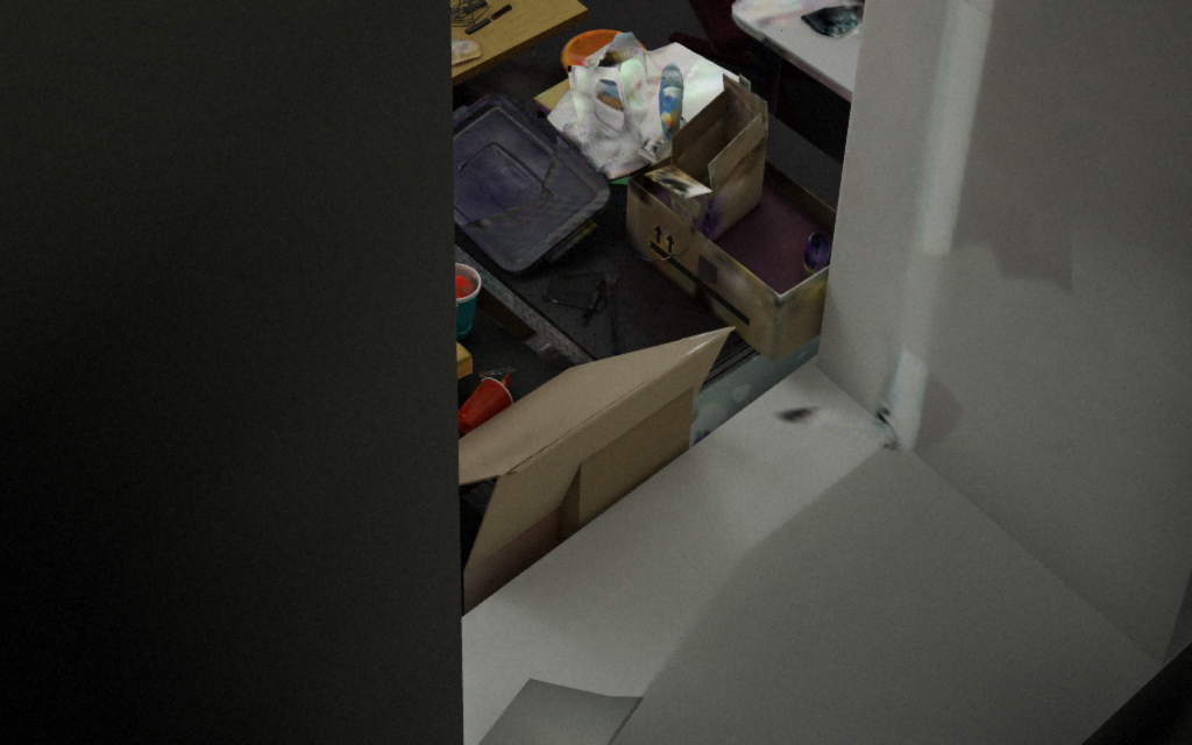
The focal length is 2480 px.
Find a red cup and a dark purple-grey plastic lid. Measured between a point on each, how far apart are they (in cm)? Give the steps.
Red cup: at (485, 403), depth ≈ 436.4 cm
Dark purple-grey plastic lid: at (520, 219), depth ≈ 460.9 cm
Gap in the image plane ≈ 34.3 cm
Depth gap = 460.9 − 436.4 = 24.5 cm
Straight-line distance = √(gap in the image plane² + depth gap²) = √(34.3² + 24.5²) = 42.2 cm
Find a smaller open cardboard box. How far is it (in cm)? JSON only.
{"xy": [729, 186], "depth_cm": 440.1}
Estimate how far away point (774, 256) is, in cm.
443.7
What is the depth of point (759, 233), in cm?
447.8
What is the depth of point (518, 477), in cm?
393.4
